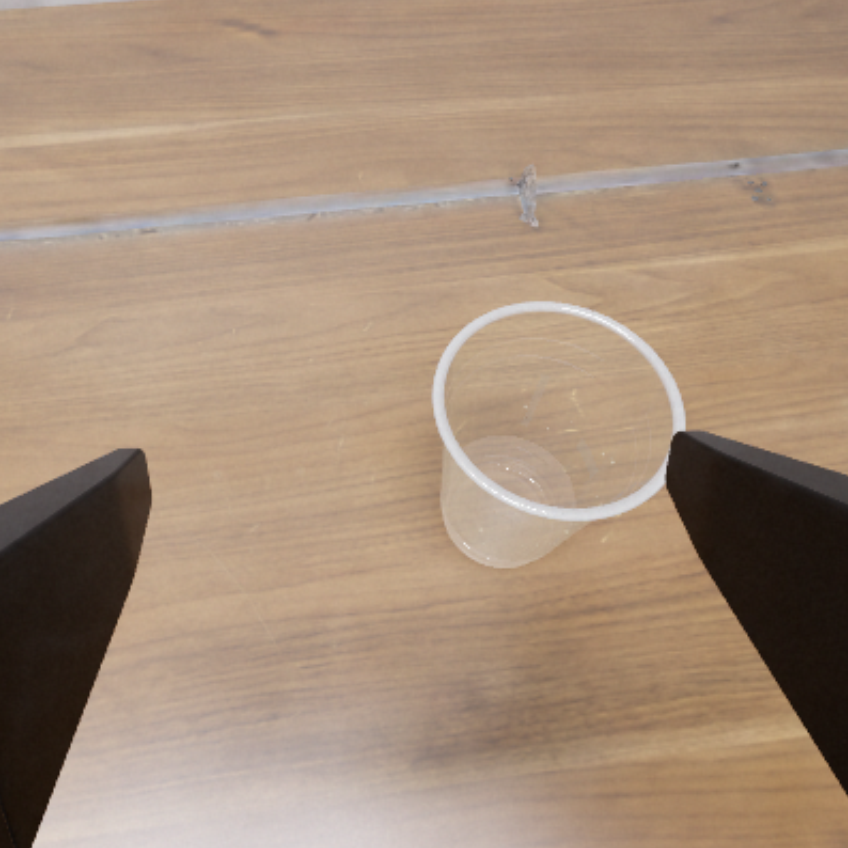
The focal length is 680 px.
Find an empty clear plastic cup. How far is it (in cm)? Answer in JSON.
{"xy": [539, 451], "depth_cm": 36.2}
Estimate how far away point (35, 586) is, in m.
0.078
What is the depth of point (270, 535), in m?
0.362
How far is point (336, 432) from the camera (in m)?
0.392
